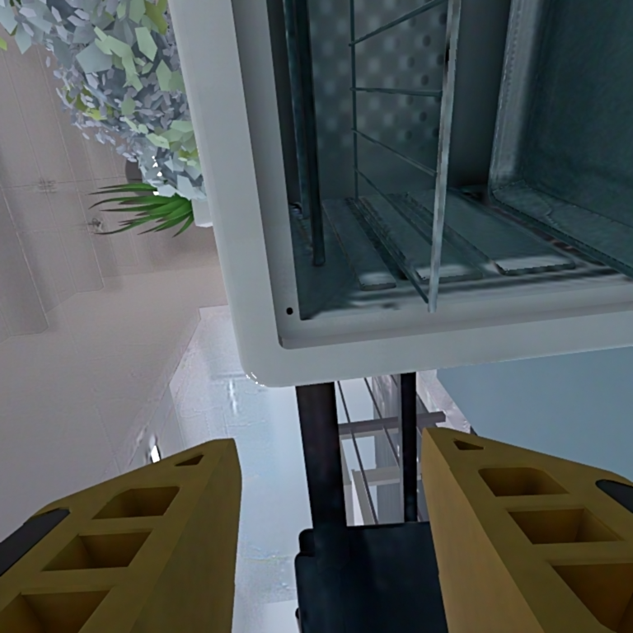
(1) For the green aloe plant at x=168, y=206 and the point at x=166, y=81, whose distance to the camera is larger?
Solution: The green aloe plant at x=168, y=206.
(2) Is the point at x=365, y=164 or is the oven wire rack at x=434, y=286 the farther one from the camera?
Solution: The point at x=365, y=164.
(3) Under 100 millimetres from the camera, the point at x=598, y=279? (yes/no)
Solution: No.
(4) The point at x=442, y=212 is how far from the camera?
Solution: 163 millimetres.
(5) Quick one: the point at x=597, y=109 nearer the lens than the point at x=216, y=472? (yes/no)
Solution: No.
